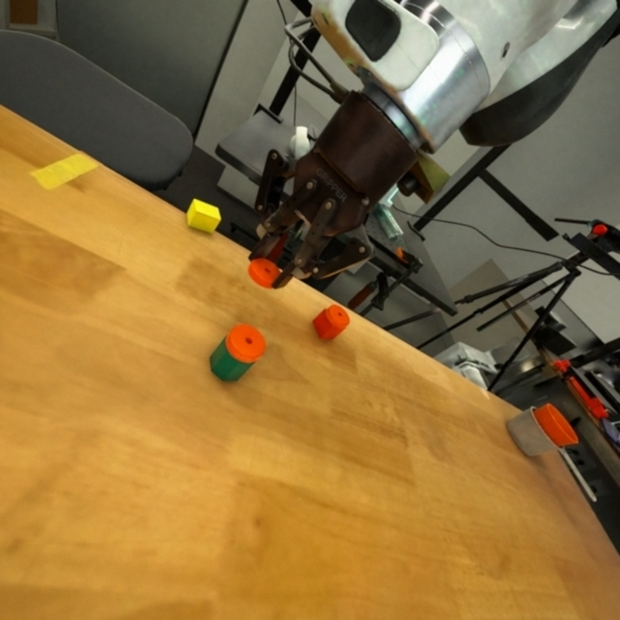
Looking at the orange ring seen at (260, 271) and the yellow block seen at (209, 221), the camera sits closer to the orange ring.
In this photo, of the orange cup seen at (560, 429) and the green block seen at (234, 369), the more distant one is the orange cup.
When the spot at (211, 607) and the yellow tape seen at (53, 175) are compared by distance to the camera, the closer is the spot at (211, 607).
